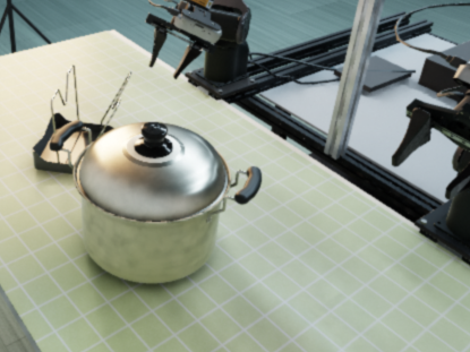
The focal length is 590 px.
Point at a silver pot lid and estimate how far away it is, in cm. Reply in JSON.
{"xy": [160, 173], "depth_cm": 78.1}
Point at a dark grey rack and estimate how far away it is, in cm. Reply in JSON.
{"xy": [40, 152], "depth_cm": 107.7}
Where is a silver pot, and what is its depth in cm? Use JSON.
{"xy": [177, 256], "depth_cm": 80.5}
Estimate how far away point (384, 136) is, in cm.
121.7
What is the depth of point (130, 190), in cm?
76.2
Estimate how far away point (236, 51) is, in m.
1.27
